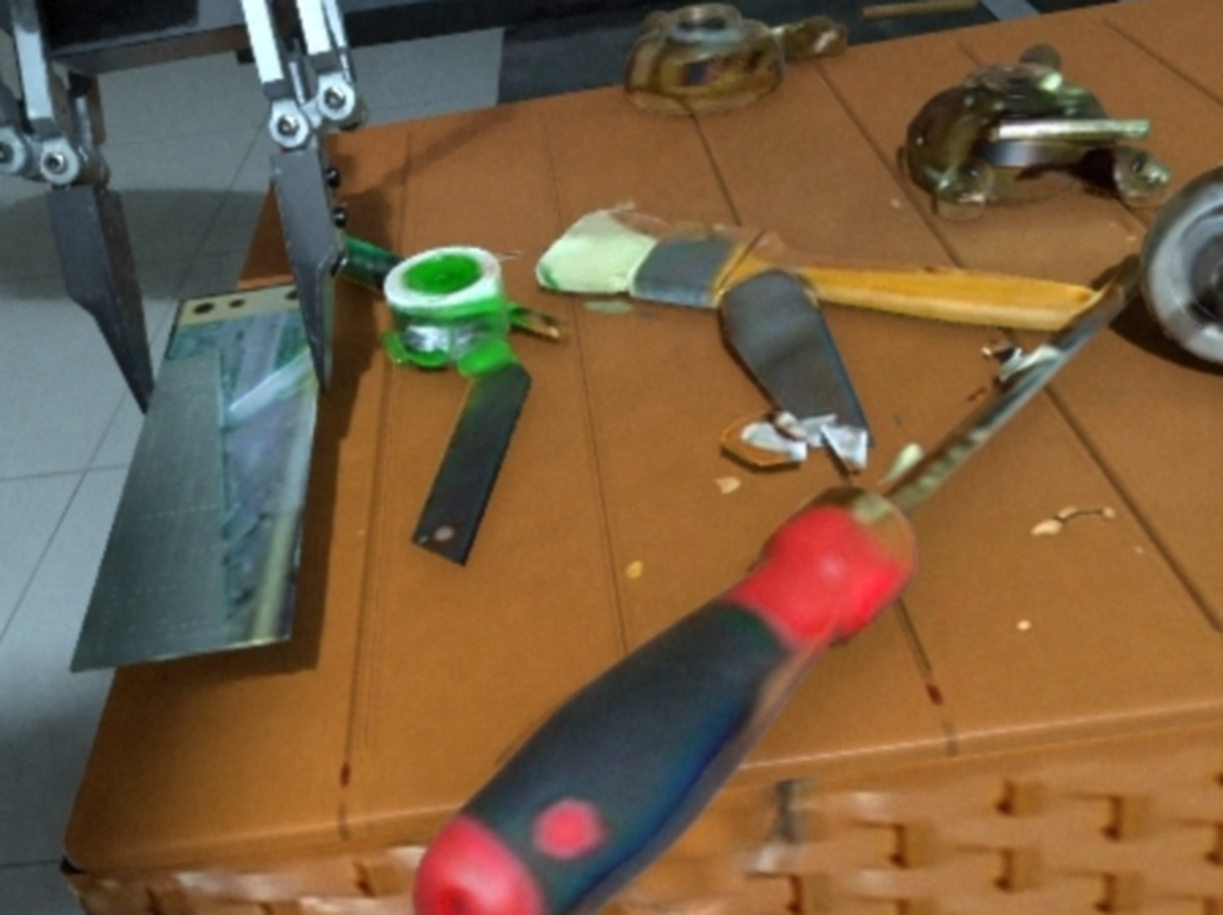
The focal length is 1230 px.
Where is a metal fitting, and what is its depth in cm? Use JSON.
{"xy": [1033, 113], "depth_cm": 41.2}
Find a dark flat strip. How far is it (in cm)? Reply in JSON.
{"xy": [502, 396], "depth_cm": 36.3}
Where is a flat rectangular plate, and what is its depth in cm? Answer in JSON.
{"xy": [205, 442], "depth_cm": 30.3}
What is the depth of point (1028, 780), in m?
0.251
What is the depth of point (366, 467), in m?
0.350
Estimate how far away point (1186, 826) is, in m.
0.262
